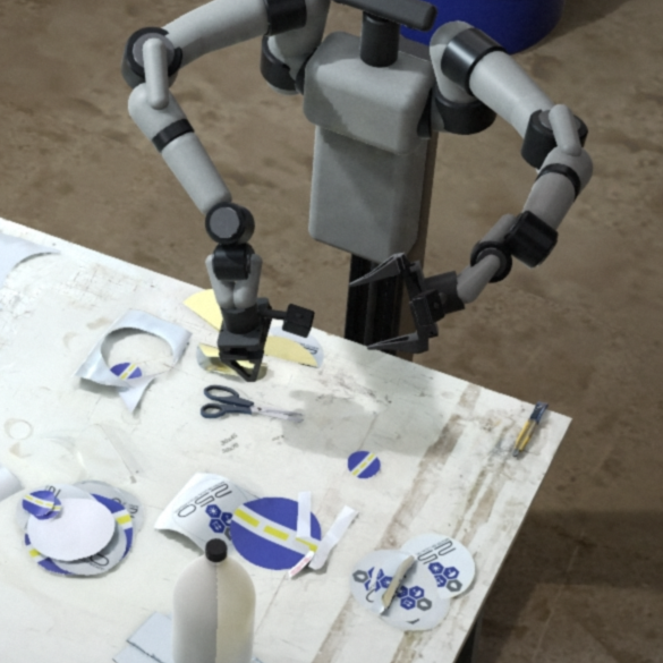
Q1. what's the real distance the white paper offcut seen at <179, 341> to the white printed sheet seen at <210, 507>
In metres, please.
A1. About 0.35 m apart.

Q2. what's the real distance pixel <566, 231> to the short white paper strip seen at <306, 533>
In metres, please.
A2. About 1.95 m apart.

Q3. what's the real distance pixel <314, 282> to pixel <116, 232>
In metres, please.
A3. About 0.43 m apart.

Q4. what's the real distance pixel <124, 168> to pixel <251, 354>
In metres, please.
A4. About 1.88 m apart.

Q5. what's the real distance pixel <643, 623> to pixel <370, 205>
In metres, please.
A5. About 1.21 m apart.

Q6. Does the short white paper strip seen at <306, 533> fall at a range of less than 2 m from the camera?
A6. Nope.

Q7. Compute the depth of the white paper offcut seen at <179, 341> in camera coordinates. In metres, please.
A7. Close to 4.61 m.

